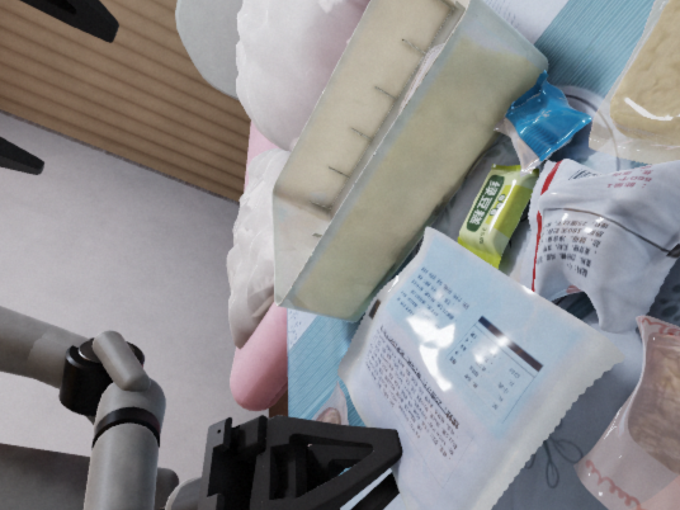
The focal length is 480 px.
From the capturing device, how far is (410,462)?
23.9cm

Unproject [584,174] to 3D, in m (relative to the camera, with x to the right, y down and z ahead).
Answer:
(0.136, -0.045, 0.268)

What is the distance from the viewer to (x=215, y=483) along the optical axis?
0.25m

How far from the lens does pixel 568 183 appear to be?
0.25 m

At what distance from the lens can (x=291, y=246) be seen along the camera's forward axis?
0.58m

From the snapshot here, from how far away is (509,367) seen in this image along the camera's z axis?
21.5cm

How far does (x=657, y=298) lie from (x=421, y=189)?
0.700ft

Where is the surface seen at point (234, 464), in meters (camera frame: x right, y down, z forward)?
(-0.061, 0.122, 0.273)

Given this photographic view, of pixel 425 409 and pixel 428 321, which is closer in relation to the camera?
pixel 425 409

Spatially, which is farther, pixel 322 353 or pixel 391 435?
pixel 322 353

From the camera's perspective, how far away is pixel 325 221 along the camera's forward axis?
2.204 ft

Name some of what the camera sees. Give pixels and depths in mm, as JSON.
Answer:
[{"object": "cream storage box", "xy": [333, 259], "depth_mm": 449}, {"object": "clear snack packet", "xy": [652, 458], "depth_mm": 201}, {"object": "white snack bag", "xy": [598, 222], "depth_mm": 229}, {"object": "yellow pastry packet", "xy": [666, 93], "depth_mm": 244}, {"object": "large pale blue snack bag", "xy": [481, 367], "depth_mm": 225}, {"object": "blue packet", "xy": [542, 131], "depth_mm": 325}]

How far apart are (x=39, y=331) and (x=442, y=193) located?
19.82 inches

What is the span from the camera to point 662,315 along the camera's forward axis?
236mm

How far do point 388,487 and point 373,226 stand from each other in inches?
9.14

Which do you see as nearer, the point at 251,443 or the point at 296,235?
the point at 251,443

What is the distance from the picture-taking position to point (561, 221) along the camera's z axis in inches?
9.59

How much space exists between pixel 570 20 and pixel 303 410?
1.520 ft
